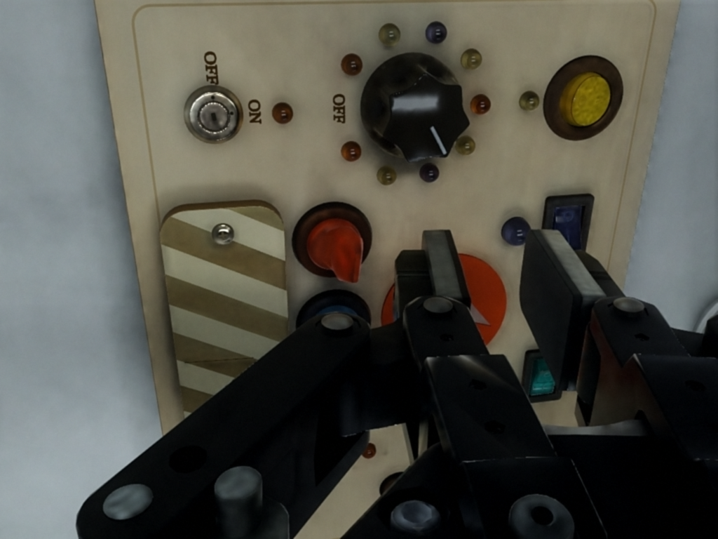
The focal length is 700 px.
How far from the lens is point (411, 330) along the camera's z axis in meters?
0.12

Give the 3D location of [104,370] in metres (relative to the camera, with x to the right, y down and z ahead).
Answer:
(-0.085, 0.034, 0.234)

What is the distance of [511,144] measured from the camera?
194 mm

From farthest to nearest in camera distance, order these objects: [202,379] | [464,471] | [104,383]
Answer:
[104,383], [202,379], [464,471]

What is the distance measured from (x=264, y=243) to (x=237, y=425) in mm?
97

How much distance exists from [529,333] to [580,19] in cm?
9.6

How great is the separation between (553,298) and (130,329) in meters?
0.14

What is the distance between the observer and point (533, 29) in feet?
0.59

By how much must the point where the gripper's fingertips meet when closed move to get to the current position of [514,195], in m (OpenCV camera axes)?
(0.014, -0.021, 0.032)

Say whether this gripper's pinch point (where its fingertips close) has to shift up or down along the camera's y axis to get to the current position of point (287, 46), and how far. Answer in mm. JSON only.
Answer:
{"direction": "up", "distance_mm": 54}

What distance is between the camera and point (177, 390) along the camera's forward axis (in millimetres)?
209

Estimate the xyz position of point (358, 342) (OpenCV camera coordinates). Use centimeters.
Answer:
(0.0, 1.2, 11.5)

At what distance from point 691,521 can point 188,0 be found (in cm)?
14.5

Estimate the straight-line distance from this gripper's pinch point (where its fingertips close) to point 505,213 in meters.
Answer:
0.04

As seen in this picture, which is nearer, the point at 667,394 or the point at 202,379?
the point at 667,394

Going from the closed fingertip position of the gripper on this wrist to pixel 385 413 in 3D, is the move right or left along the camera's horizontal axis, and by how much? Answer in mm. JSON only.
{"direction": "left", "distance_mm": 26}

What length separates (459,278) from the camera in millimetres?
139

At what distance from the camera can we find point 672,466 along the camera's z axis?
0.285ft

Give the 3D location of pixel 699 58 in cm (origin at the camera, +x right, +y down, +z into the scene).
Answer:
(11.0, -6.8, 22.5)

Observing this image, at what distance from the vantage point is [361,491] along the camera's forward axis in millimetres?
242

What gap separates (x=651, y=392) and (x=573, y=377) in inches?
1.76

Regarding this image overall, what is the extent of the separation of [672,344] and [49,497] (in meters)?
0.23

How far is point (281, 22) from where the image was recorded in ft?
0.55

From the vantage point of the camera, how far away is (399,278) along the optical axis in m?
0.15

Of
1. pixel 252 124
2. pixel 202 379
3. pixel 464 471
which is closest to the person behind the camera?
pixel 464 471

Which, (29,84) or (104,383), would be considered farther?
(104,383)

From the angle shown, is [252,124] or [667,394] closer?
[667,394]
